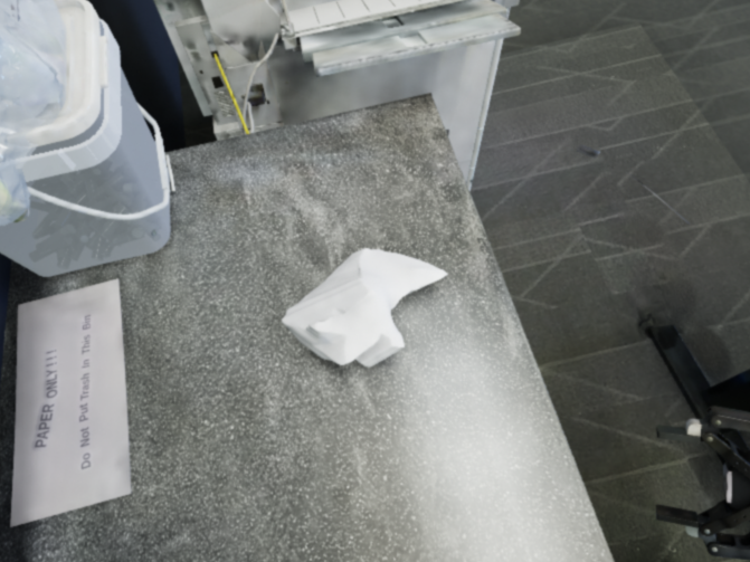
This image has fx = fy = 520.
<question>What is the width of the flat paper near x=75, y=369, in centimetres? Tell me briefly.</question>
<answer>roughly 13.7 cm</answer>
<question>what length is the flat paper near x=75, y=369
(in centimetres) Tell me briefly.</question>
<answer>It measures roughly 26.8 cm.</answer>
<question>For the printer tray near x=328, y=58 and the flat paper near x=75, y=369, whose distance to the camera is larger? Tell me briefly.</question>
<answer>My answer is the printer tray.</answer>
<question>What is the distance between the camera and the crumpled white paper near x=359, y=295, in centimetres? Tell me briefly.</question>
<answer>55.9 cm.</answer>
